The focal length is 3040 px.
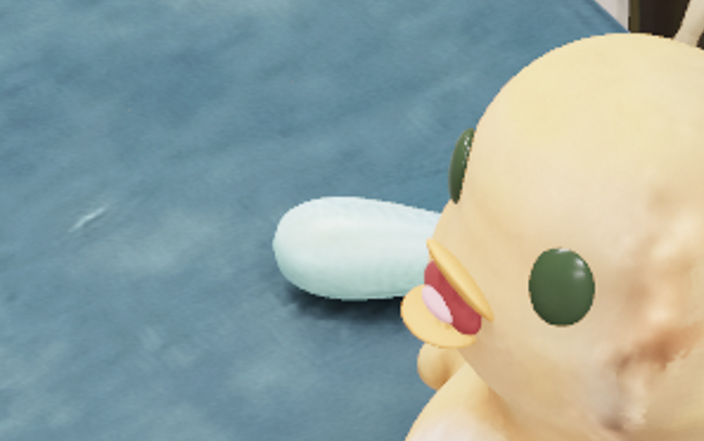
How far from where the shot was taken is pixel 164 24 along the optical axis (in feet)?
3.50

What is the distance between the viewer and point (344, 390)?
0.90 meters

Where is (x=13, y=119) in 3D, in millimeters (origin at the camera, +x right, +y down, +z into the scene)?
(-113, -34, 1024)

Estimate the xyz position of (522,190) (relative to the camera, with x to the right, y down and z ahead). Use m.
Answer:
(0.038, -0.007, 0.671)

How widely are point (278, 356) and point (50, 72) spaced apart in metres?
0.18

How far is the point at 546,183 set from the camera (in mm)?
667

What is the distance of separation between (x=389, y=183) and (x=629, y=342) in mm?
324

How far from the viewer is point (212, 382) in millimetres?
910

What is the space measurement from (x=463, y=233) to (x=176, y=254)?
27.9 centimetres

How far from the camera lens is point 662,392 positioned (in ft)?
2.20

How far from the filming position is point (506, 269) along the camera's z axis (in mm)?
679

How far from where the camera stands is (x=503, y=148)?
0.68m

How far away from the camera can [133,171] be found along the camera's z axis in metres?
1.00

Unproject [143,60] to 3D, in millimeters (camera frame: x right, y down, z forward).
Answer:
(-71, -55, 1049)

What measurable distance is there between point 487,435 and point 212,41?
0.36 metres

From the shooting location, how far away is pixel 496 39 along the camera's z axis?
105.0 centimetres
